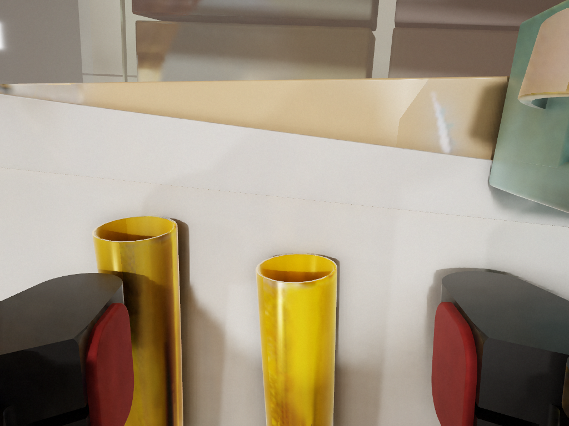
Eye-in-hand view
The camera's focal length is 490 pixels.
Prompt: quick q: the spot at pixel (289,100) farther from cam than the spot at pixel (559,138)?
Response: yes

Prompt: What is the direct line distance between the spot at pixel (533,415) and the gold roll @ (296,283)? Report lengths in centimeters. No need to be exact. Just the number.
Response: 7

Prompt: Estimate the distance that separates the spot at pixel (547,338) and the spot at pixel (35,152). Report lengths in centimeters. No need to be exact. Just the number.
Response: 18

